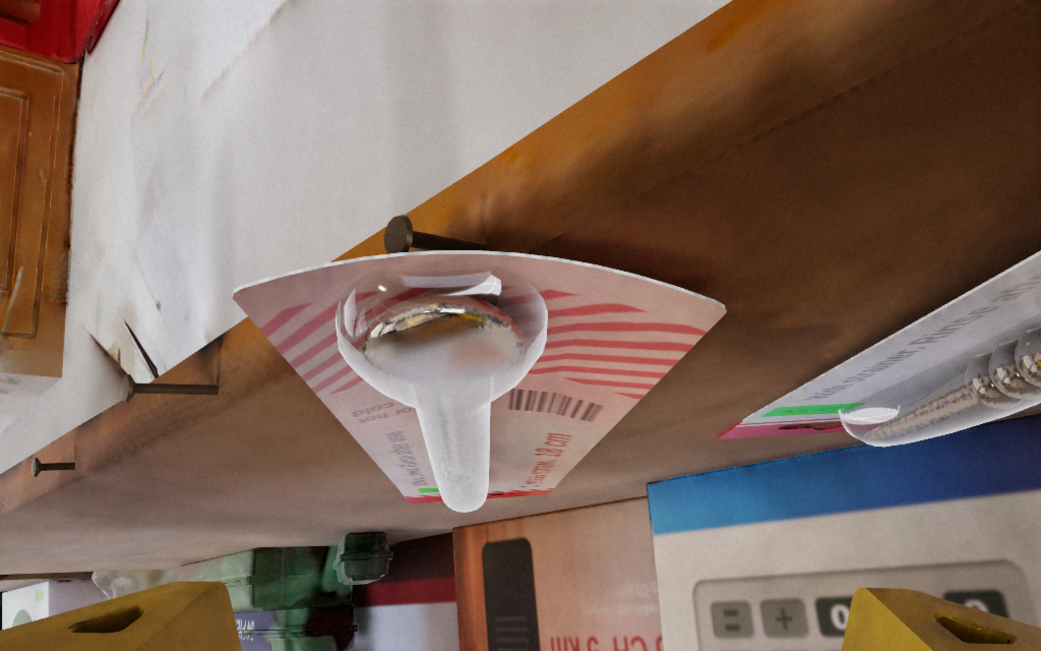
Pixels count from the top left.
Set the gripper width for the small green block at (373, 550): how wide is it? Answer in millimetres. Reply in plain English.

The span of the small green block at (373, 550) from edge to edge is 30 mm.

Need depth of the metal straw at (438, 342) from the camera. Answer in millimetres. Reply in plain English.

Looking through the camera, the metal straw at (438, 342) is about 98 mm away.

